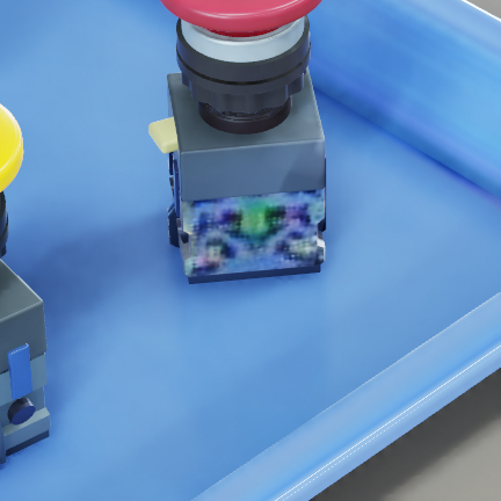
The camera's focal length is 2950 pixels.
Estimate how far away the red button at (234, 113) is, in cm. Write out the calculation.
True size ≈ 3.3 cm
Endpoints: (168, 112), (318, 115)
Apparent size = √((318 − 168)² + (115 − 112)²) = 150 px
Depth = focal length × true size / apparent size = 2950 × 3.3 / 150 = 64.9 cm
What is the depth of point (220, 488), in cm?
57.5
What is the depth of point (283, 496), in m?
0.574
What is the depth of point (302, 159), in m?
0.644
